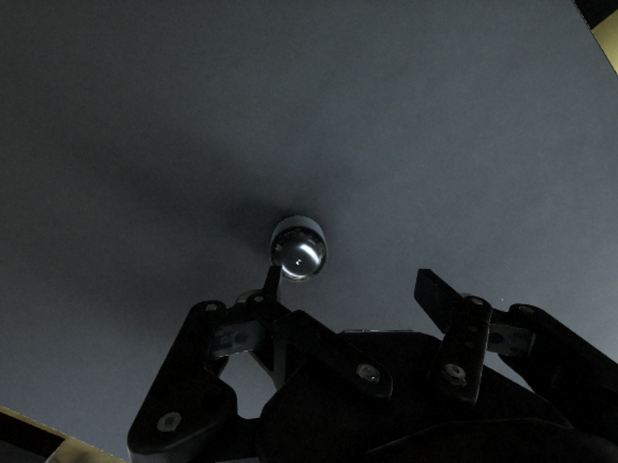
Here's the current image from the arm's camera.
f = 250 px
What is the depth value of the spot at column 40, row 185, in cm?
Depth: 22.8 centimetres.
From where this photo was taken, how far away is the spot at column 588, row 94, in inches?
It's about 9.0 inches away.
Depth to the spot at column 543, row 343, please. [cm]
It's roughly 10.7 centimetres from the lens.
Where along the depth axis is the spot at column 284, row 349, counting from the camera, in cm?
The depth is 9.0 centimetres.
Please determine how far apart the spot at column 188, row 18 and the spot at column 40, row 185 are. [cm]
Roughly 19.5 centimetres.
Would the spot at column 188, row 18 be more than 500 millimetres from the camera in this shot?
No.
